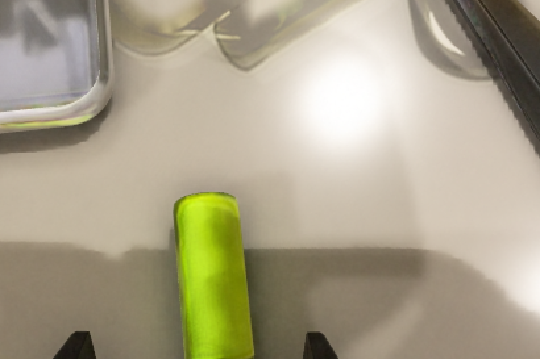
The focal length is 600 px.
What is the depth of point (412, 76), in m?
0.174
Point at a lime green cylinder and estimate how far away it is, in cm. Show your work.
Location: (207, 355)
Edge pixels: (179, 294), (247, 287)
Apparent span = √((247 - 179)² + (294 - 287)²) = 68 px
True span ≈ 1.7 cm
Depth = focal length × true span / apparent span = 600 × 1.7 / 68 = 15.0 cm
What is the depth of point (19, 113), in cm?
16.0
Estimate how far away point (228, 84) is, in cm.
17.4
